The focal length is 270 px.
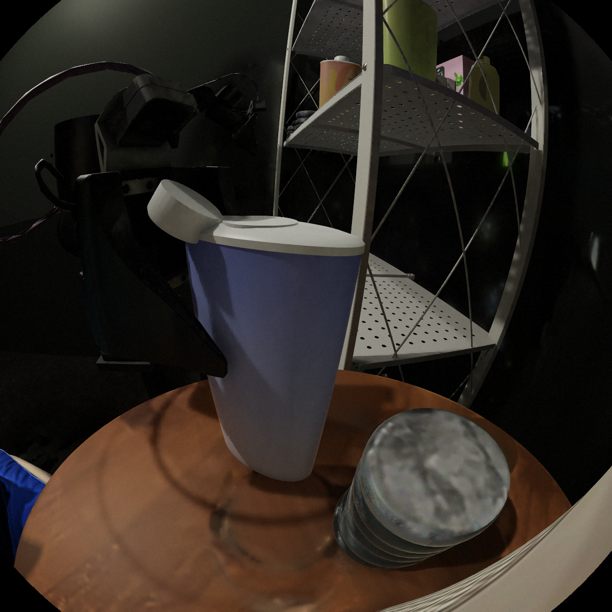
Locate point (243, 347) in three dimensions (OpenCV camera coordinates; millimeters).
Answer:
(-31, 21, 130)

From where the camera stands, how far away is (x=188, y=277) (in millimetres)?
212

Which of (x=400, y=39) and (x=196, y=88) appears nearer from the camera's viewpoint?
(x=400, y=39)

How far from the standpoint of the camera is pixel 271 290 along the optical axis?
0.111 metres

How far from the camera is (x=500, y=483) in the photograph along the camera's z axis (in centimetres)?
8.7

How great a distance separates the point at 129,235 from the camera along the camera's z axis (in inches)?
4.34

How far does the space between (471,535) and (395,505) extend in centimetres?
4.0

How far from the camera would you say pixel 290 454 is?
0.166 metres

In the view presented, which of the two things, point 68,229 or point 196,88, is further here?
point 196,88

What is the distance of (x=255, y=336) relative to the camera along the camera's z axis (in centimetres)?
12.4

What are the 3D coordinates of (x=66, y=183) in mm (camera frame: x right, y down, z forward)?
(-186, -95, 135)

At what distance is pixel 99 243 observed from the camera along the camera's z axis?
0.098 meters

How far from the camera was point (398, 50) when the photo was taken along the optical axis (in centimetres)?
23.3

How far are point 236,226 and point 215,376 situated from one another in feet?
0.249

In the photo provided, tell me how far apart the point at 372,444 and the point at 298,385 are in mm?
48

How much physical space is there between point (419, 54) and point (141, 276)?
42.8 centimetres

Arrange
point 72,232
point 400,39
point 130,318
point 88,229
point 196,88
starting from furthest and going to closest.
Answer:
1. point 196,88
2. point 400,39
3. point 72,232
4. point 130,318
5. point 88,229
